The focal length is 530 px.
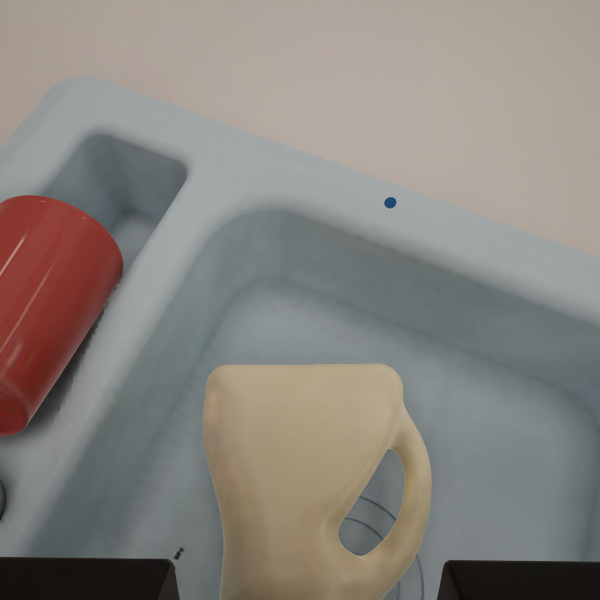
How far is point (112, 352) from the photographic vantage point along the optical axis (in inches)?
6.21

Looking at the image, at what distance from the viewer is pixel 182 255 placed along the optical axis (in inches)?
6.80

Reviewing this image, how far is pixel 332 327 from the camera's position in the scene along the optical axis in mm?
228

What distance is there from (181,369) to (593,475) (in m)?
0.16

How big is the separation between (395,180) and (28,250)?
0.22 meters

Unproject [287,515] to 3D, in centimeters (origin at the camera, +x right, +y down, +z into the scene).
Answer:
(-0.3, 5.5, 13.6)

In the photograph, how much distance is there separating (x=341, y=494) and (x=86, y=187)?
14.7 centimetres

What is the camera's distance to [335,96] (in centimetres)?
33.3

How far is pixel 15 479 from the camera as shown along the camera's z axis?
0.467 feet

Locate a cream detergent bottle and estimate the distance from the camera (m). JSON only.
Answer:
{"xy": [265, 455], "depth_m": 0.142}

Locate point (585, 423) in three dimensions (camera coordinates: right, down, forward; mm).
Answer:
(113, 49, 211)

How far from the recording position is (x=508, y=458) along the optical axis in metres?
0.21

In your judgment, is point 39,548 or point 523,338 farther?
point 523,338

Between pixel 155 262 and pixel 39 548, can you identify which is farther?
pixel 155 262

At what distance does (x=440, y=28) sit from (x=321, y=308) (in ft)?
0.81

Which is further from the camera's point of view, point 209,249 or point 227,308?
point 227,308

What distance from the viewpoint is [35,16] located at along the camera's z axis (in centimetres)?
35.0

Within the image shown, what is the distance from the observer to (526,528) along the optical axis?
7.86 inches
